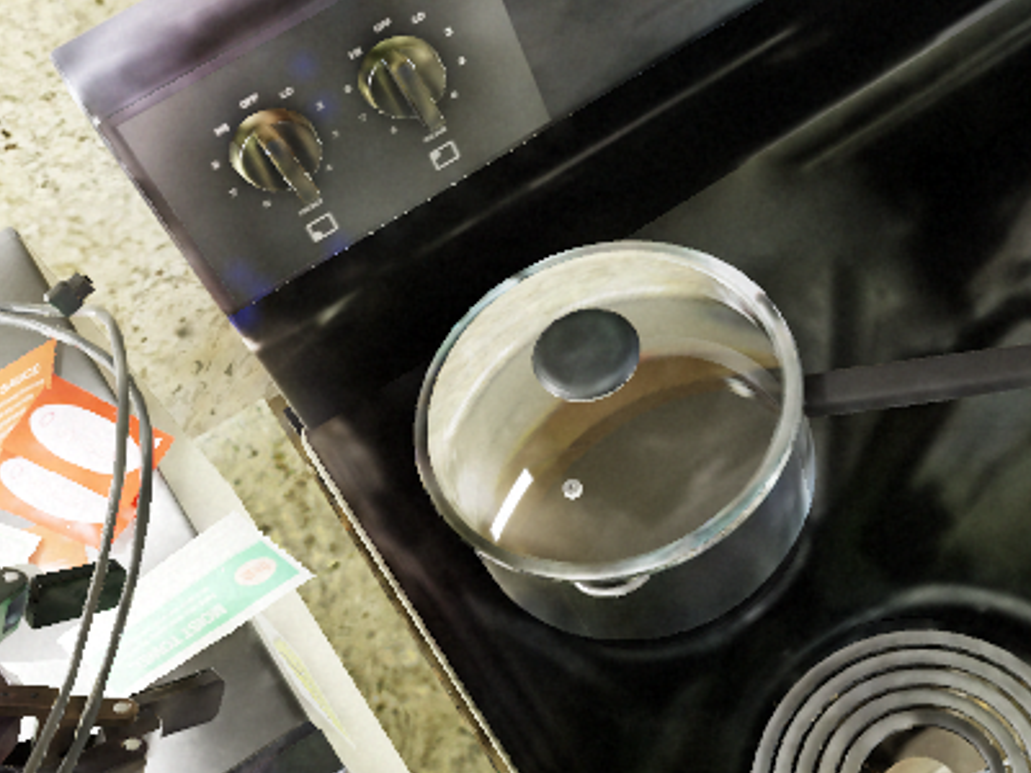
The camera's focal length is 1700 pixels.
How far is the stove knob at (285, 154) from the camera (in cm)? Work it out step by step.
Real span ≈ 4.4 cm
Edge pixels: (229, 151), (322, 157)
Span in the image = √((322 − 229)² + (157 − 151)²) = 93 px
Distance from the camera = focal length × real span ÷ span in the image = 1700 × 4.4 ÷ 93 = 80.4 cm
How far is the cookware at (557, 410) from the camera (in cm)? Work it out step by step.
Real span ≈ 20.1 cm
Edge pixels: (414, 410), (795, 410)
Span in the image = 795 − 414 = 381 px
Distance from the camera = focal length × real span ÷ span in the image = 1700 × 20.1 ÷ 381 = 89.7 cm
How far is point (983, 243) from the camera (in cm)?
102.0
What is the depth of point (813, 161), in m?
1.066
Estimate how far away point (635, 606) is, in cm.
86.3
